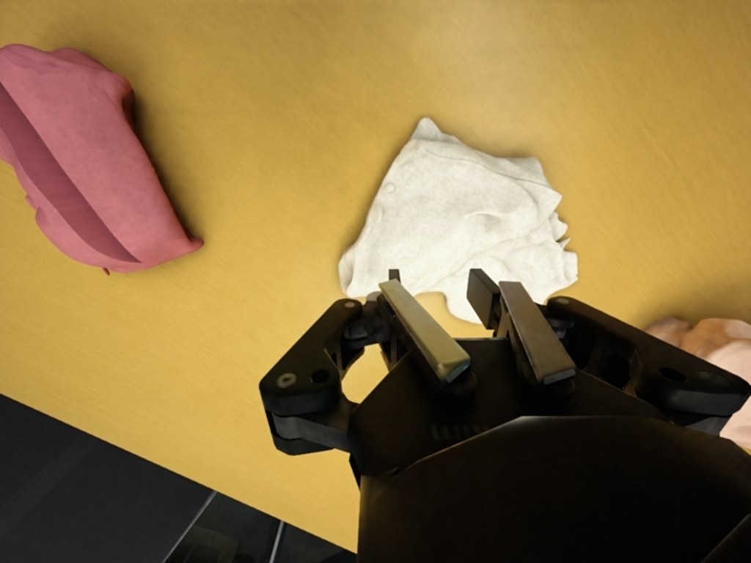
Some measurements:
> State the distance between the gripper fingertips and the pink cloth at [85, 111]. (Unit: centimetres) Reply in plain English.
The pink cloth at [85, 111] sits 28.9 cm from the gripper's fingertips.
> From the camera, how far is point [424, 78]? (Unit: centimetres) Reply in plain English.
From the lens, point [424, 78] is about 24.0 cm away.
> In the end effector's frame, what is the left/right and up/down move toward point [643, 177]? (Unit: centimetres) Reply in plain English.
To aim the arm at point [643, 177], jog it 23.6 cm to the right and 5.7 cm up.
